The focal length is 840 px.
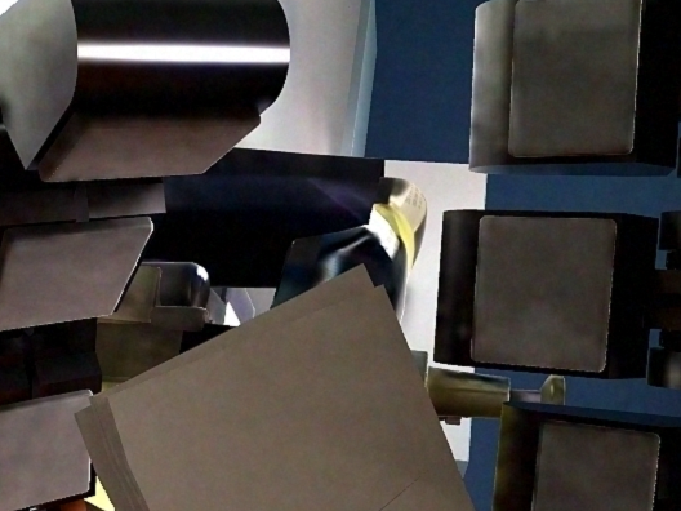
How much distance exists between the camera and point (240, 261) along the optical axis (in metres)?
0.443

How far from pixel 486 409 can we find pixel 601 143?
223mm

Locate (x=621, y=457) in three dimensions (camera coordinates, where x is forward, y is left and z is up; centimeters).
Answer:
(15.2, -5.0, -3.7)

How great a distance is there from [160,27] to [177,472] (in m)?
0.058

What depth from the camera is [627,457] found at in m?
0.152

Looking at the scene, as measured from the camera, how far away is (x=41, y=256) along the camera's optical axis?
14.4 cm

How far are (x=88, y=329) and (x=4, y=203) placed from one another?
59 millimetres

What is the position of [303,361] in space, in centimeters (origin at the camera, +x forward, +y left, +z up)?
(13.7, 0.6, -1.7)

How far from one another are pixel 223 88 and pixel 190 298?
0.270 m

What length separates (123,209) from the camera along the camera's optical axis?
0.148 m

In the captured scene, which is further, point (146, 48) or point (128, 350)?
point (128, 350)

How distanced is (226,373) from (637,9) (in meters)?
0.088

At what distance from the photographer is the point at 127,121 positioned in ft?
0.349

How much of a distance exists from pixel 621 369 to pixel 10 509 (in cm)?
13.8

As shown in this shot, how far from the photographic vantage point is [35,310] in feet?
0.522

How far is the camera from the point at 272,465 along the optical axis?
0.411ft

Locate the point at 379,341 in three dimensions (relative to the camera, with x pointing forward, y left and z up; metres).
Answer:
(0.151, -0.007, -0.015)

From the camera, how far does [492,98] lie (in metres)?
0.153

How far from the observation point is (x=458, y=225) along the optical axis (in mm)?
157
